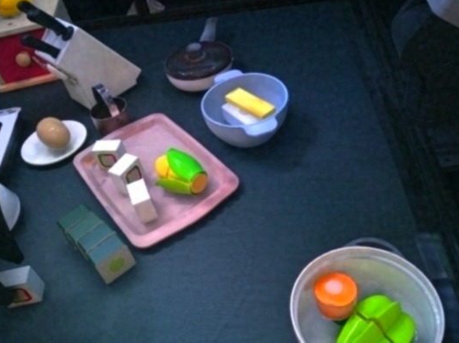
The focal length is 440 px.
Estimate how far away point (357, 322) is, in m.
0.369
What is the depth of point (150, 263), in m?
0.487
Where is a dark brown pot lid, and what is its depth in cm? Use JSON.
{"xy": [186, 64], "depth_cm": 69.7}
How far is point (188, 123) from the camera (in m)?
0.659
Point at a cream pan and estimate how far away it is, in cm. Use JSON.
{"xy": [202, 87], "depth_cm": 69.4}
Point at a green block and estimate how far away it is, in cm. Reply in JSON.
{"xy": [90, 239], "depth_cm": 47.5}
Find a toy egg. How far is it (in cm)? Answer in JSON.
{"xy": [55, 140], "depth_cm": 63.0}
